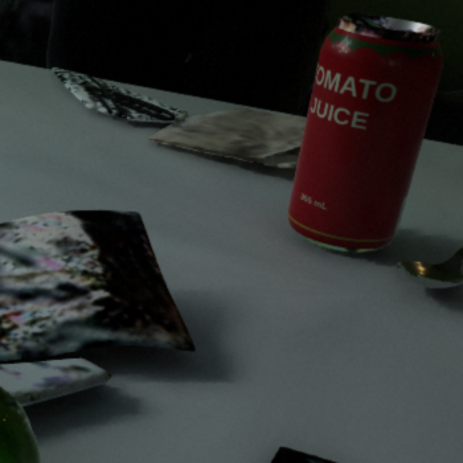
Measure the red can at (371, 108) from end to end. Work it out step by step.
True size ≈ 13.5 cm
Opposite edges: (342, 251), (390, 17)
Apparent size = √((390 − 342)² + (251 − 17)²) = 239 px
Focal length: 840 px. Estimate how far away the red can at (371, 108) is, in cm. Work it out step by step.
Distance from the camera = focal length × true size ÷ apparent size = 840 × 13.5 ÷ 239 = 47.4 cm
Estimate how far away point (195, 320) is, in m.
0.393
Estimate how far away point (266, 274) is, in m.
0.451
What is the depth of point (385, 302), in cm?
43.6
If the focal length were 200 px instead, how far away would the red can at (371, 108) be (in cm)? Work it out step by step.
Distance from the camera = focal length × true size ÷ apparent size = 200 × 13.5 ÷ 239 = 11.3 cm
